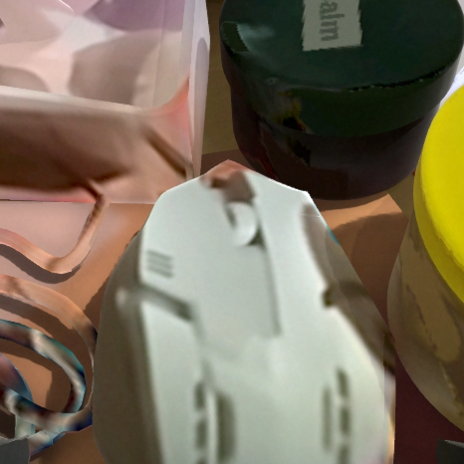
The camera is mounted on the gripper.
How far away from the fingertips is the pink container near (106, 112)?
11.0 centimetres

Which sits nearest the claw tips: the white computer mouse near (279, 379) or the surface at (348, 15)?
the white computer mouse near (279, 379)

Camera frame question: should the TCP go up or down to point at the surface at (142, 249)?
up

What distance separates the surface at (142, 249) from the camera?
20.3 centimetres

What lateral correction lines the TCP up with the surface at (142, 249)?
2.4 centimetres to the left

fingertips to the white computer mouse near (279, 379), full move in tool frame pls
1.2 centimetres to the right / 1.2 centimetres up / 0.7 centimetres forward

